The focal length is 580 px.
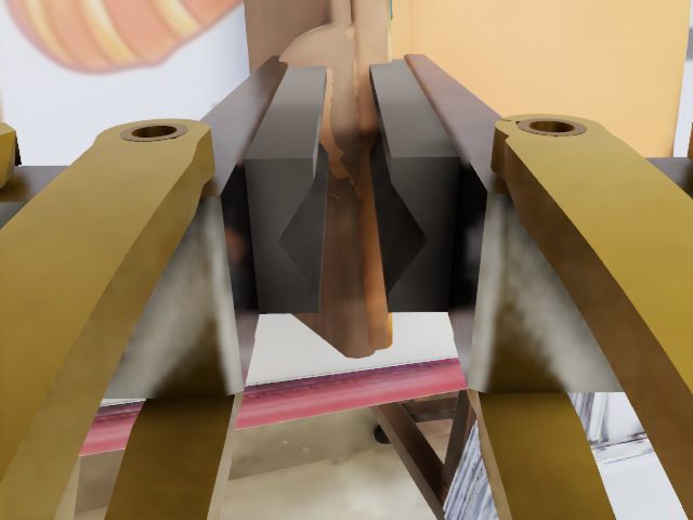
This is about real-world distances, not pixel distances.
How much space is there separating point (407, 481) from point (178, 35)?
119.3 cm

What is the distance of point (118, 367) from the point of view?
59mm

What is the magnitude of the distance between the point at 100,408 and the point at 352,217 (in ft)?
0.563

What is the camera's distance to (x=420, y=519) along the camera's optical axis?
1.148 metres

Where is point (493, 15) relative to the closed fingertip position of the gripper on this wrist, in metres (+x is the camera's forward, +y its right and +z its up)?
(0.081, 0.051, 0.054)

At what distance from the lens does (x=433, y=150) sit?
0.216ft

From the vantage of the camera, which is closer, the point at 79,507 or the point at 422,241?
the point at 422,241

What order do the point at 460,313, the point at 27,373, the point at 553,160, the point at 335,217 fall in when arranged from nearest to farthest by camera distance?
1. the point at 27,373
2. the point at 553,160
3. the point at 460,313
4. the point at 335,217

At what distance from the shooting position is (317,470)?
1.269 metres

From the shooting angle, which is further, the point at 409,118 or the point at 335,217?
the point at 335,217

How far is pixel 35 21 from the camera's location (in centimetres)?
18.4

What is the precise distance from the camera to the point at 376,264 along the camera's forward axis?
0.441ft

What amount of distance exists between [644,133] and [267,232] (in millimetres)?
217

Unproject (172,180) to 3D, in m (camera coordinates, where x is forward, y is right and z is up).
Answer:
(0.041, -0.012, 0.006)

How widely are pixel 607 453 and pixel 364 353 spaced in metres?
0.697

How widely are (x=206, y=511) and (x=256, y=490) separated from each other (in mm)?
1264

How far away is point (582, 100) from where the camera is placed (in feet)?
0.738

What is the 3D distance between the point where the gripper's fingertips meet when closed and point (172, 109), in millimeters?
104

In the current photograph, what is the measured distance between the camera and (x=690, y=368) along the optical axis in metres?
0.022

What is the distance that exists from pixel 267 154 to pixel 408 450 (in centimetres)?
95.7

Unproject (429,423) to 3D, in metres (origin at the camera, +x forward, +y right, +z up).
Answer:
(1.359, 0.193, -0.379)

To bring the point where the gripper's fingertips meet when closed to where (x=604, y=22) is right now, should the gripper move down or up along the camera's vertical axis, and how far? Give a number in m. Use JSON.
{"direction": "up", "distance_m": 0.056}

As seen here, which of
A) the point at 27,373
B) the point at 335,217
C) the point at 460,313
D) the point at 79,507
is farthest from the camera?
the point at 79,507

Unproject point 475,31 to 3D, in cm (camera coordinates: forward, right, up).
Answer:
(20.6, 4.6, 8.0)

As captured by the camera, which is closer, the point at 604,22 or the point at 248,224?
the point at 248,224

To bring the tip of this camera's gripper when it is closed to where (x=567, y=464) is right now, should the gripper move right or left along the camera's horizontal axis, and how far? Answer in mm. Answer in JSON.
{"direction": "right", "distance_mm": 20}

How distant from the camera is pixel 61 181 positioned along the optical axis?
0.042 meters
